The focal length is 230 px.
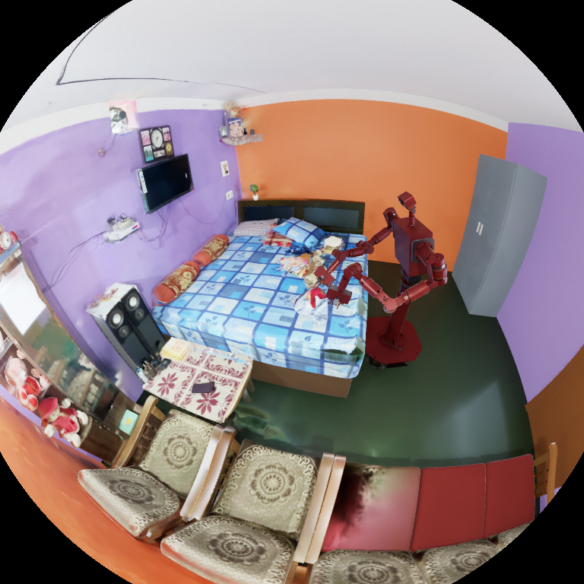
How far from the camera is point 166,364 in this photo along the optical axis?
5.178ft

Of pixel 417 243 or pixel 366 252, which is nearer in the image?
pixel 417 243

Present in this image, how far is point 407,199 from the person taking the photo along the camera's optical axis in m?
1.150

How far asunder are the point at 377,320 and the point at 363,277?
3.716 ft

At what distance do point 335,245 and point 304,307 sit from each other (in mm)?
997

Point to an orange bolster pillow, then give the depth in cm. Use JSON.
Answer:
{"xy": [166, 295], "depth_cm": 188.5}

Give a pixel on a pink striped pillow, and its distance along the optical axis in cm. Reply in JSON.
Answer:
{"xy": [255, 226], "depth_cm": 288.6}

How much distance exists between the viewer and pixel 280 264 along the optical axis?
7.302ft

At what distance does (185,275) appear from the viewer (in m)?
2.105

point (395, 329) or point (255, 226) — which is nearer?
point (395, 329)

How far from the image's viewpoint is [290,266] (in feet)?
6.918

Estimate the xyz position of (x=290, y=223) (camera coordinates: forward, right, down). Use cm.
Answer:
(267.1, -1.4, -82.6)

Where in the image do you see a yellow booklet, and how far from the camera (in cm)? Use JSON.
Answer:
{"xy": [179, 350], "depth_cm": 167.8}

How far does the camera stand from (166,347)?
1.701m

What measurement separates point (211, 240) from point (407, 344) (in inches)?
95.77

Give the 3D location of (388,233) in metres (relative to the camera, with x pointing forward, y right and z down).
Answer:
(1.659, 0.758, -0.464)

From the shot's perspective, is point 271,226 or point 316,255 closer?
point 316,255

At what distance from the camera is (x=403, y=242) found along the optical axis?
1.336 m

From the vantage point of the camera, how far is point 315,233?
2603mm

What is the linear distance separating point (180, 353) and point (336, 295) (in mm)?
1298

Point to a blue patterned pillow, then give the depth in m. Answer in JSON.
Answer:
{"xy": [303, 231], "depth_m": 2.603}
